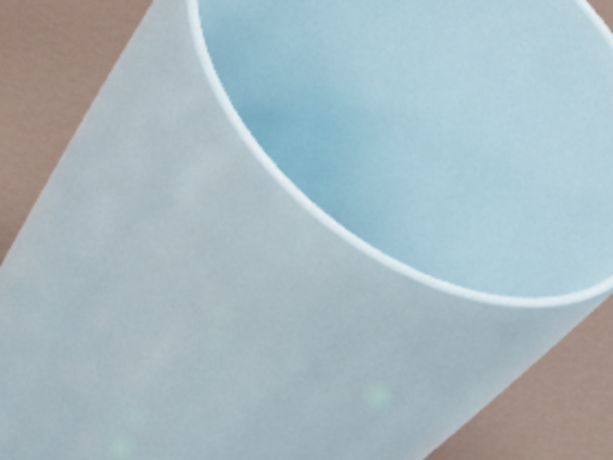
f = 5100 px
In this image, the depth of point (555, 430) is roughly 75 cm.
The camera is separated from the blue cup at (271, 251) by 63 cm.
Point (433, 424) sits 65 cm from the camera.
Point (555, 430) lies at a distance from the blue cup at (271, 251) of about 13 cm.
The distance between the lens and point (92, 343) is 65 cm.
